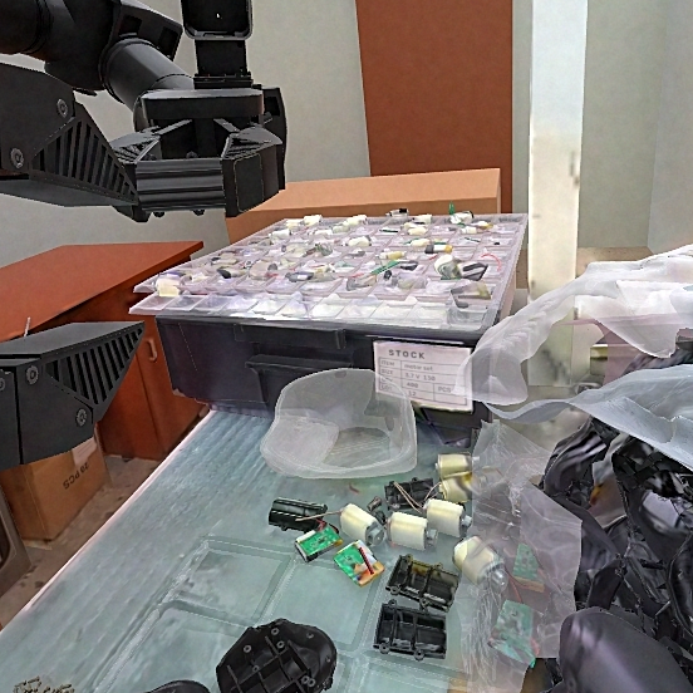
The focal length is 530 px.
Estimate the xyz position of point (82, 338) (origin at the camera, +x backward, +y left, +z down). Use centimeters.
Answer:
(-16.2, 8.0, -0.3)

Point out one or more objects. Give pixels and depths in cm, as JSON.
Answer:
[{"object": "cream-white motor", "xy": [450, 514], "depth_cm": 37.6}, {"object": "black housing", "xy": [603, 664], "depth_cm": 23.7}]

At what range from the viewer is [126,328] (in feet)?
0.60

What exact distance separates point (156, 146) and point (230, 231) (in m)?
1.36

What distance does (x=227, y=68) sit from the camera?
1.233 feet

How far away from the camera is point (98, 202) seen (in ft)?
0.59

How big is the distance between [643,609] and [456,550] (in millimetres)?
105

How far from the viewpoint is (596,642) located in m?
0.24

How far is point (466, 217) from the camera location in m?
0.71

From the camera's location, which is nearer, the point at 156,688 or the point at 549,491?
the point at 156,688

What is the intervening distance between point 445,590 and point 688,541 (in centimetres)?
14.7

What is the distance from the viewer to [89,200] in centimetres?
17.4

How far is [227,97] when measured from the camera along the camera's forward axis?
1.094 feet

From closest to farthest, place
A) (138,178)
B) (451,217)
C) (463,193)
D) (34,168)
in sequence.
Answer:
(34,168) → (138,178) → (451,217) → (463,193)

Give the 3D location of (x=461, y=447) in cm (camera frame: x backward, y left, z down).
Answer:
(-46.8, -9.8, 8.4)

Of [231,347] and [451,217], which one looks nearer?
[231,347]

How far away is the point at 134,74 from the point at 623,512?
0.60 m

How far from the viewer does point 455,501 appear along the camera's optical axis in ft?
1.35
